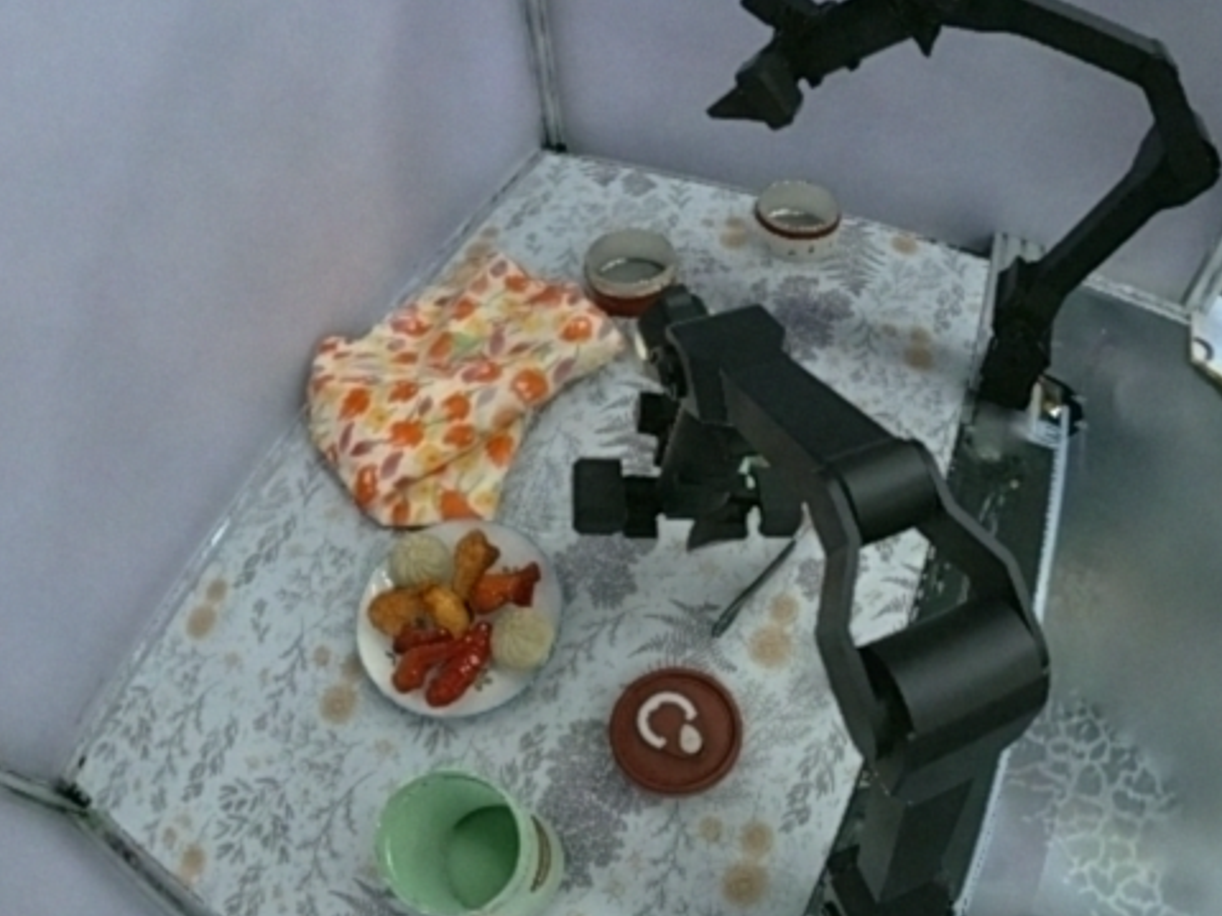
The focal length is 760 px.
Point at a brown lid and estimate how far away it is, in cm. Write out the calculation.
Location: (672, 715)
Edge pixels: (609, 732), (741, 732)
Size in pixels = 741 - 609 = 132 px
Actual size ≈ 11.2 cm
Depth = focal length * actual size / size in pixels = 760 * 11.2 / 132 = 64.5 cm
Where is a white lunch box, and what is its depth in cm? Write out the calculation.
Location: (781, 210)
Edge pixels: (755, 221), (841, 221)
Size in pixels = 841 - 755 = 86 px
Actual size ≈ 11.4 cm
Depth = focal length * actual size / size in pixels = 760 * 11.4 / 86 = 100.7 cm
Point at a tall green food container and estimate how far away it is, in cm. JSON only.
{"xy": [473, 856], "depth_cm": 56.7}
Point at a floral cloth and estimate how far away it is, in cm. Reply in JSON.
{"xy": [447, 363], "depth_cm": 84.8}
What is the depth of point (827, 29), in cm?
56.3
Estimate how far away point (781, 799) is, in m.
0.592
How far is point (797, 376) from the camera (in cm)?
37.9
